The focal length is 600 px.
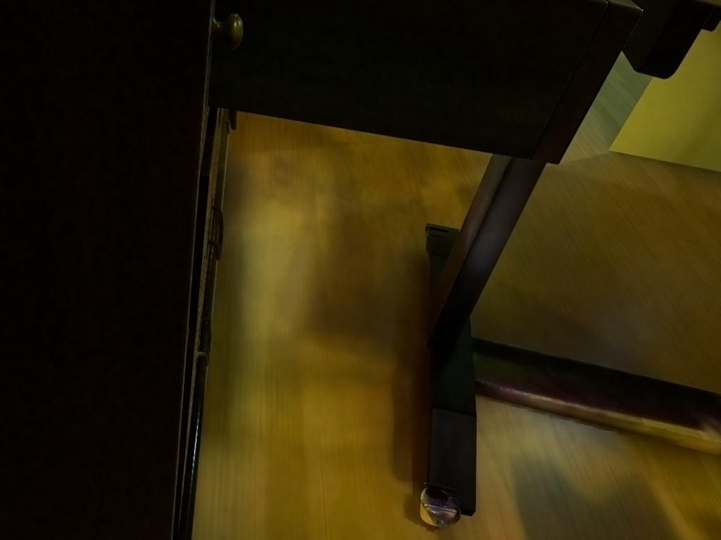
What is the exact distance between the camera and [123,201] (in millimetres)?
302

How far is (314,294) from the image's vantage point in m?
1.21

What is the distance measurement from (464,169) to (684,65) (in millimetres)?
766

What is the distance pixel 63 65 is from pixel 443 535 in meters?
0.85

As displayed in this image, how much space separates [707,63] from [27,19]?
2047mm

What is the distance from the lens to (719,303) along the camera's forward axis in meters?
1.52

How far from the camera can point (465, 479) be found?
0.91 m

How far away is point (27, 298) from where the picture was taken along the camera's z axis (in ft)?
1.11

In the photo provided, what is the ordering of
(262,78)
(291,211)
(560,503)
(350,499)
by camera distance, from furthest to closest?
(291,211) → (560,503) → (350,499) → (262,78)

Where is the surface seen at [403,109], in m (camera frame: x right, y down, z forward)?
(0.025, -0.093, 0.348)

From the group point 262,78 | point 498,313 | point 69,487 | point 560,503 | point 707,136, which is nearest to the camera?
point 262,78

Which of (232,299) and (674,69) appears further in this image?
(232,299)

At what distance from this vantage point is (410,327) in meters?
1.21

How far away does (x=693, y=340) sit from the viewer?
1.39m

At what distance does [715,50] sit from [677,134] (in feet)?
0.95

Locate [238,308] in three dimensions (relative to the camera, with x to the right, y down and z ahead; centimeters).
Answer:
(-23.2, 7.3, 113.6)

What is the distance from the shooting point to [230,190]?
139.7 cm

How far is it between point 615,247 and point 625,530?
833 mm

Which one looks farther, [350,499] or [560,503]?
[560,503]

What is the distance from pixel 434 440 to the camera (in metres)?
0.93

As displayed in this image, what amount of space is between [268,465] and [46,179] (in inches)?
28.20

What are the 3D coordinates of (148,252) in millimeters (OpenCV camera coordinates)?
(-115, -9, 327)

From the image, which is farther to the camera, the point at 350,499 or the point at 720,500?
the point at 720,500
